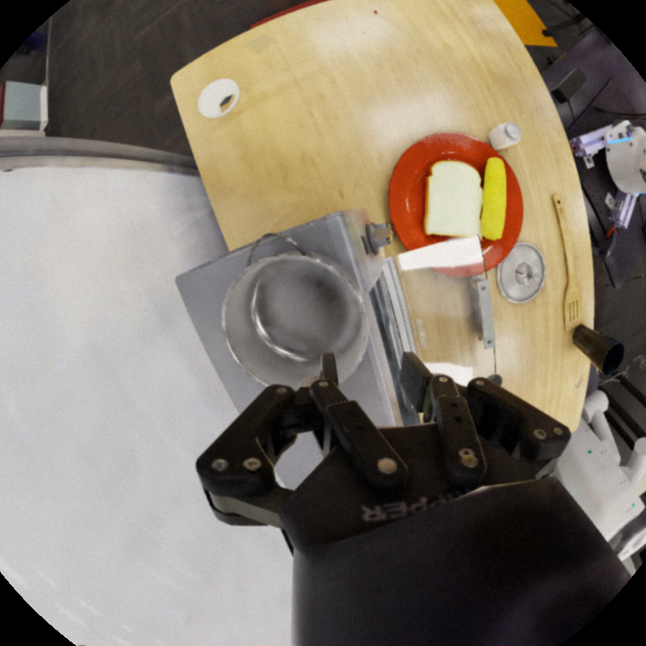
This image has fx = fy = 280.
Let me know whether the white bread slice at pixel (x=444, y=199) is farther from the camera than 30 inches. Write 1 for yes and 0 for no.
0
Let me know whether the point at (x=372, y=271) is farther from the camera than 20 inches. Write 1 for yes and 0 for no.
0
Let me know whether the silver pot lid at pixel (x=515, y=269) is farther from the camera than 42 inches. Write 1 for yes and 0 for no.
0
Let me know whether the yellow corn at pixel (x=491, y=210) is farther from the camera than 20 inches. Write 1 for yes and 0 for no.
0
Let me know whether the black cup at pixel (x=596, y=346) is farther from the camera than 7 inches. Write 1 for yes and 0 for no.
1
